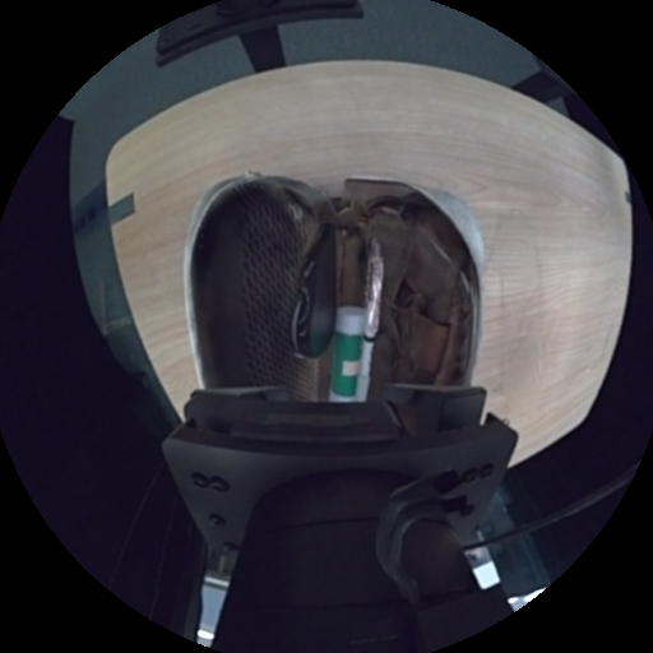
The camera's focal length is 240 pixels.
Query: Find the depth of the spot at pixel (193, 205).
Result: It's 6.0 in away.
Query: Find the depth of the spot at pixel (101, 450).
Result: It's 22.2 in away.
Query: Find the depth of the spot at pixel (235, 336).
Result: It's 4.1 in away.
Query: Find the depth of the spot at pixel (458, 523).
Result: It's 2.1 in away.
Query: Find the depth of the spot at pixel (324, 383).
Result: It's 8.1 in away.
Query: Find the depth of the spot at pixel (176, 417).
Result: It's 40.3 in away.
